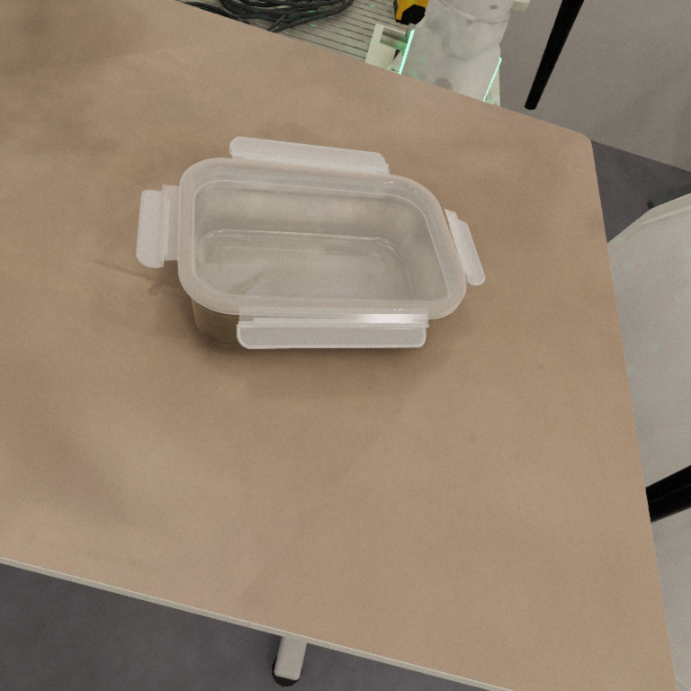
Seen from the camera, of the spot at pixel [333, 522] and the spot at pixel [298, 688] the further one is the spot at pixel [298, 688].
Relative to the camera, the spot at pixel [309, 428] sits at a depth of 34.2 centimetres.
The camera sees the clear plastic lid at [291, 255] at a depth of 34.1 centimetres.
